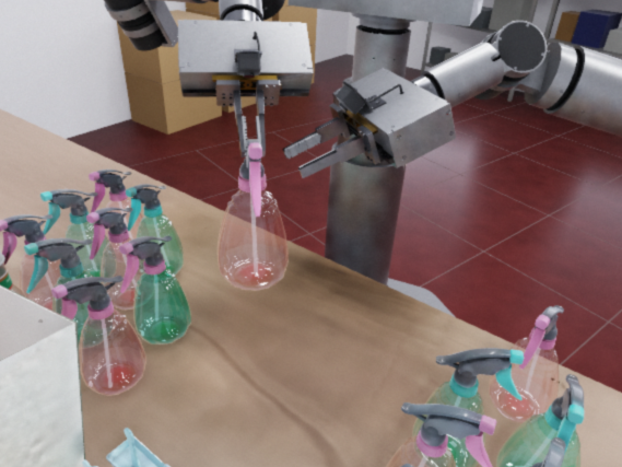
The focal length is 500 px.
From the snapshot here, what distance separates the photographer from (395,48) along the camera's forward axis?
881 mm

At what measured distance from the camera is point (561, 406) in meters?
0.536

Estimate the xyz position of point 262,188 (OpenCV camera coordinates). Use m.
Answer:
(-0.054, -0.050, 0.557)

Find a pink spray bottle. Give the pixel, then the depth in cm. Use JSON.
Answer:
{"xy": [102, 357], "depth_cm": 66.8}

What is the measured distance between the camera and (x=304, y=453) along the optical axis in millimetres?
650

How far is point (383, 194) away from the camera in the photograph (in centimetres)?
101.0

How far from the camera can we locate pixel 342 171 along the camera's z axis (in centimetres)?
100.5

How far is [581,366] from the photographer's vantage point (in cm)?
179.9

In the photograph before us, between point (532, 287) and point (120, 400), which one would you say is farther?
point (532, 287)

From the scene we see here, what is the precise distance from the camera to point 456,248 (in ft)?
7.889

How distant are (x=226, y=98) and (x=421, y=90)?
0.216 m

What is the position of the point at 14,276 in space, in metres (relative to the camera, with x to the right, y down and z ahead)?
(-0.548, 0.079, 0.925)

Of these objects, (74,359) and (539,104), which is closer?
(74,359)

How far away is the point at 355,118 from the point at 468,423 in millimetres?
333

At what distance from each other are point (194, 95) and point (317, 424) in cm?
45.9

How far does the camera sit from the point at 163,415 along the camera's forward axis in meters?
0.690

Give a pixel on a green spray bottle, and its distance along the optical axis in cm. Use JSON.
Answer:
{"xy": [172, 311], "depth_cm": 76.3}

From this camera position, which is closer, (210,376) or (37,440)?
(37,440)

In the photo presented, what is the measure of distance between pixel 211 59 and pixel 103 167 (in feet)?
2.916
